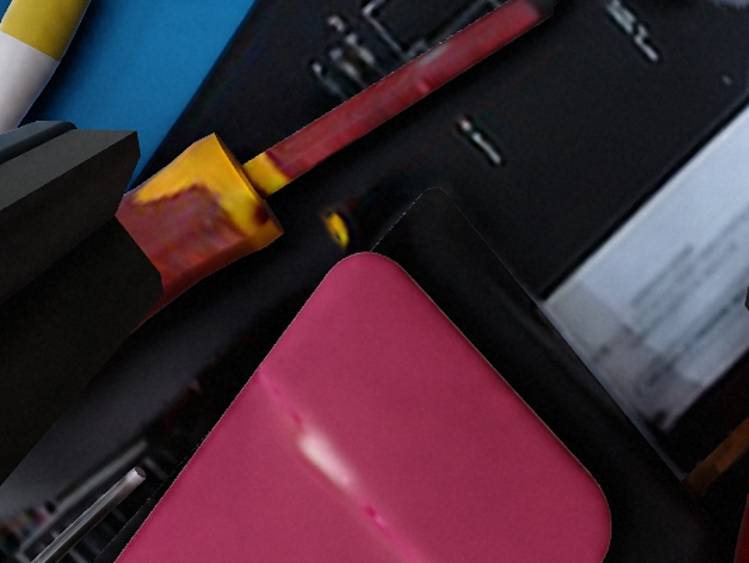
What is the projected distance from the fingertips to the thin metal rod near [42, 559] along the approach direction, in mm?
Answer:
19
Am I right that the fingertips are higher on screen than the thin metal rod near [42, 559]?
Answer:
Yes.
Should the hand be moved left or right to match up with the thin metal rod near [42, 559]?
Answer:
left
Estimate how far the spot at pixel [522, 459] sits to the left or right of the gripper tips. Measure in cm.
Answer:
right: 1.2
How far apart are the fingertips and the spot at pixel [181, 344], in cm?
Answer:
8.9
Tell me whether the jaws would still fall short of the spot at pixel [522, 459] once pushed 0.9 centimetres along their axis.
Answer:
Yes.
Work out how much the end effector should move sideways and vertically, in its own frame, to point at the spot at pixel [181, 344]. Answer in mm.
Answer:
left: 61, down: 48
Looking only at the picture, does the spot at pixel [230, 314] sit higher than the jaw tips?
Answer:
No.
